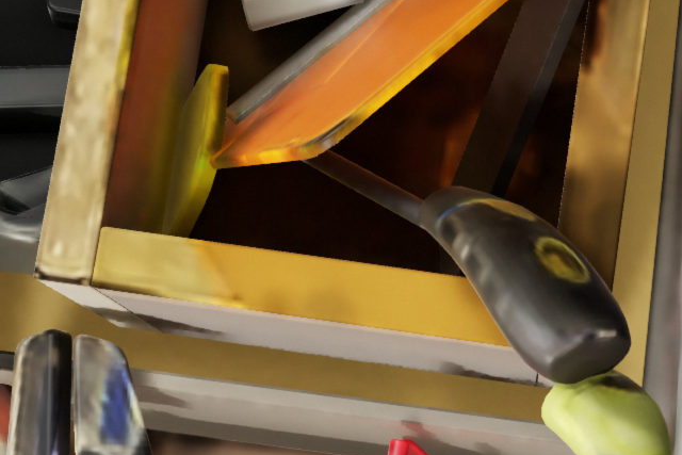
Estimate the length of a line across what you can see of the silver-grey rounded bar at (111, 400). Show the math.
Actual size: about 1.6 cm
Edges: (73, 402), (138, 400)
Size in pixels = sqrt((138 - 73)^2 + (402 - 400)^2) = 65 px
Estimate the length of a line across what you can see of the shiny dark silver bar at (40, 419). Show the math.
Actual size: about 1.6 cm
Edges: (9, 418), (70, 420)
Size in pixels = sqrt((70 - 9)^2 + (420 - 418)^2) = 61 px
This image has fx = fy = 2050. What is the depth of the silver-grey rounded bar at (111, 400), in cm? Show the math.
Depth = focal length * actual size / size in pixels = 2050 * 1.6 / 65 = 50.5 cm
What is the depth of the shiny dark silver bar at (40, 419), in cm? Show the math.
Depth = focal length * actual size / size in pixels = 2050 * 1.6 / 61 = 53.8 cm
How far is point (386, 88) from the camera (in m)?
0.456
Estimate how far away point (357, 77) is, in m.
0.488
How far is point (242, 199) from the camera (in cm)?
57.0
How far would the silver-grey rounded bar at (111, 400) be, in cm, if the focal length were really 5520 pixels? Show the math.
Depth = focal length * actual size / size in pixels = 5520 * 1.6 / 65 = 135.9 cm
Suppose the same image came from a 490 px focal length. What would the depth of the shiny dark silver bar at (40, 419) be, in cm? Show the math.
Depth = focal length * actual size / size in pixels = 490 * 1.6 / 61 = 12.9 cm
